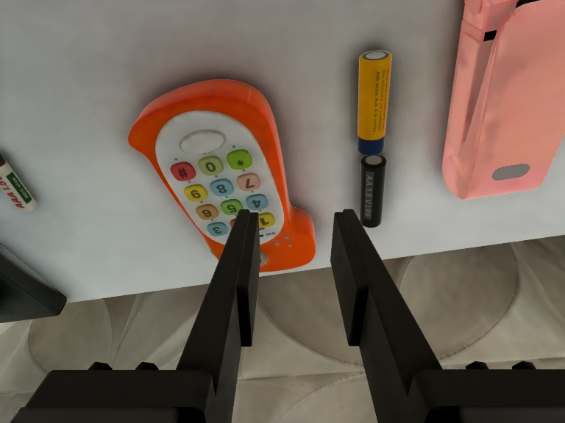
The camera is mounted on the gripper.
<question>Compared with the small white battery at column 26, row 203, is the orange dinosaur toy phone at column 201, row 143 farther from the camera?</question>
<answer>No.</answer>
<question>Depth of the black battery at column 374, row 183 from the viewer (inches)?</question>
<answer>7.2 in or so.</answer>
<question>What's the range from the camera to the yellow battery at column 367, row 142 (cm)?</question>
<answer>The depth is 16.6 cm.</answer>
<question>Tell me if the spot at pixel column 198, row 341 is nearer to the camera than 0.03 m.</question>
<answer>No.</answer>
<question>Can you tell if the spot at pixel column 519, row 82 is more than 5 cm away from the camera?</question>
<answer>Yes.</answer>
